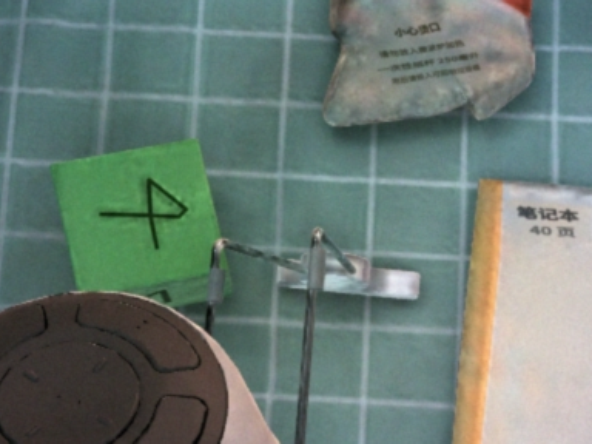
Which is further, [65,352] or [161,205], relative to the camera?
[161,205]

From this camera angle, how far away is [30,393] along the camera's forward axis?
1.129 ft

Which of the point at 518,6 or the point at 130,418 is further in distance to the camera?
the point at 518,6

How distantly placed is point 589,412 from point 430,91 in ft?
0.589

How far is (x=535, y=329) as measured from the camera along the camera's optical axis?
79.9 cm

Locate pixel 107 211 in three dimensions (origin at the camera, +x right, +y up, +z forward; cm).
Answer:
(-8.9, 0.5, 75.3)

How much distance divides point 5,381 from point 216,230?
407 mm

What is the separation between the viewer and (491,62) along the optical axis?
814 millimetres

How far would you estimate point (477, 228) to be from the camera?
811 millimetres

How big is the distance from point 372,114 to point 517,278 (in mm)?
111

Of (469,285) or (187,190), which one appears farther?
(469,285)

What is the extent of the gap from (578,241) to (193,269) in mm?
203

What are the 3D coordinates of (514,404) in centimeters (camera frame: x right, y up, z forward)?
(10.8, -9.1, 79.0)

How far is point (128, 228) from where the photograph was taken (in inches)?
29.57

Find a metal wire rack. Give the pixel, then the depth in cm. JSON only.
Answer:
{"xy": [335, 265], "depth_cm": 77.1}

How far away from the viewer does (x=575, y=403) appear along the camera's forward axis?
0.790 meters

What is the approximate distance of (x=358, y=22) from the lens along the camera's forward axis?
81.8 cm

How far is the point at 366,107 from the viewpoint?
80.8 centimetres
